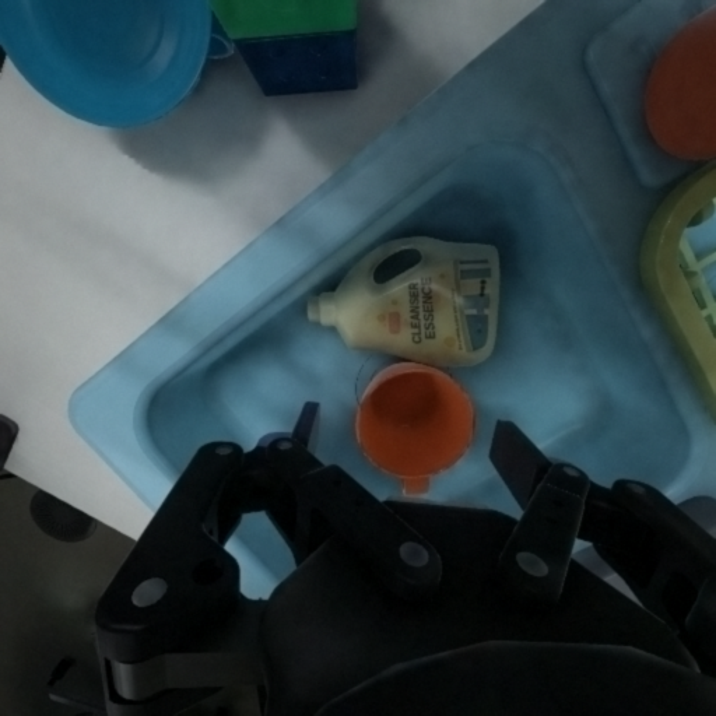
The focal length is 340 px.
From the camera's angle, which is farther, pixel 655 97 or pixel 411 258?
pixel 411 258

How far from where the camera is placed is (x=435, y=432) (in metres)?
0.192

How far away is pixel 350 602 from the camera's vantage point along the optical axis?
6.5 centimetres

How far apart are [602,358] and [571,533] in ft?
0.399

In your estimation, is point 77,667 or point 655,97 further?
point 77,667

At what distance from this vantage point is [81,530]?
1.099 metres

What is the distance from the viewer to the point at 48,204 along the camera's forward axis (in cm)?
21.5

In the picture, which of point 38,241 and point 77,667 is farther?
point 77,667

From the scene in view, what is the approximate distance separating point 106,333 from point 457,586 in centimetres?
26.7

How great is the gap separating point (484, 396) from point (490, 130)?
0.445 feet

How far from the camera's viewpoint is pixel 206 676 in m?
0.062

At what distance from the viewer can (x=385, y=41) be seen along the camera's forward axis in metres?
0.187

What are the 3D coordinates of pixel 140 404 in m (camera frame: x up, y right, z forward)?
(-0.020, -0.093, 0.144)

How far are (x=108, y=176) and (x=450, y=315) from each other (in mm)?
226

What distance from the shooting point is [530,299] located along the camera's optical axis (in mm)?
182

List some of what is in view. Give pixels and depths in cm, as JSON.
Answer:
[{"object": "orange container", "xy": [414, 413], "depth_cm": 20.2}, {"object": "dark blue block", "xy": [274, 76], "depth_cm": 17.8}]

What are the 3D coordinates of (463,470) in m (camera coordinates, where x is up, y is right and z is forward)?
(-0.071, 0.067, 0.212)

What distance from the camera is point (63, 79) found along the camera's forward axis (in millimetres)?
157
